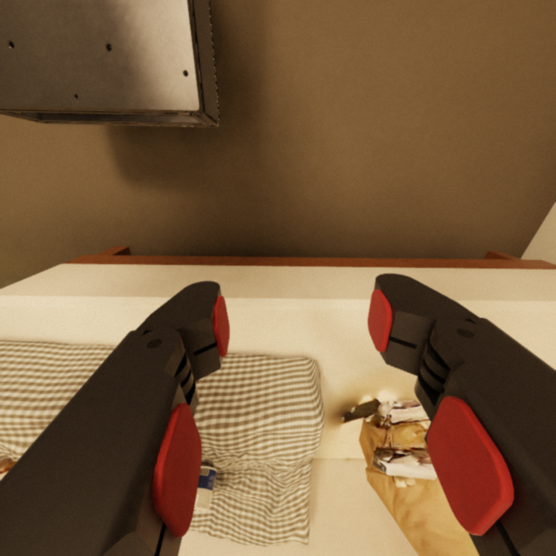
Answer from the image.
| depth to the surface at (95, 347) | 0.591 m |
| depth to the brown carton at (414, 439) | 0.704 m |
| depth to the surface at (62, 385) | 0.496 m |
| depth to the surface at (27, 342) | 0.589 m |
